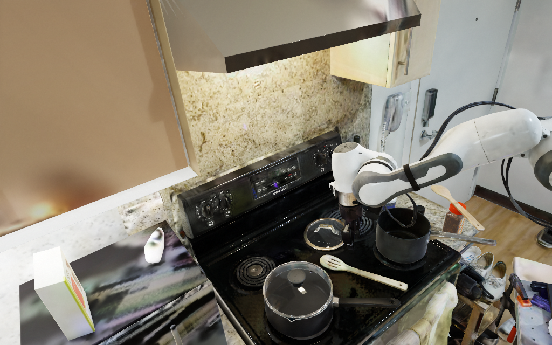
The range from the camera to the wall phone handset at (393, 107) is 1.67 m.
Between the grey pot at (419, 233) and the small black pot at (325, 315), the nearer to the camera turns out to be the small black pot.
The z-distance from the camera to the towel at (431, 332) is 1.10 m.
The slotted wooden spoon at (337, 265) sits 1.18 m from the camera.
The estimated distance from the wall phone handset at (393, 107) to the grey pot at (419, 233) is 0.71 m.
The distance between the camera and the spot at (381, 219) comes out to 1.23 m.
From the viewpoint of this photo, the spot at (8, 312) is 1.00 m away.
